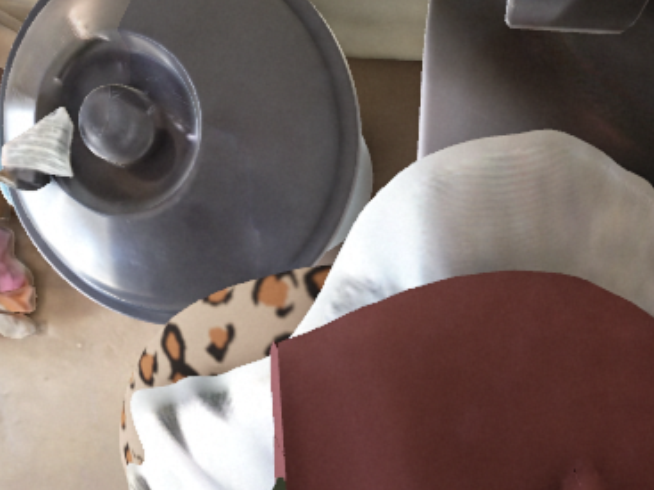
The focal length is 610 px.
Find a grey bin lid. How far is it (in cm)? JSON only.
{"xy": [132, 138], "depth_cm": 61.8}
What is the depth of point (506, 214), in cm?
17.1
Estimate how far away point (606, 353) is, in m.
0.13
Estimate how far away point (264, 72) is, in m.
0.64
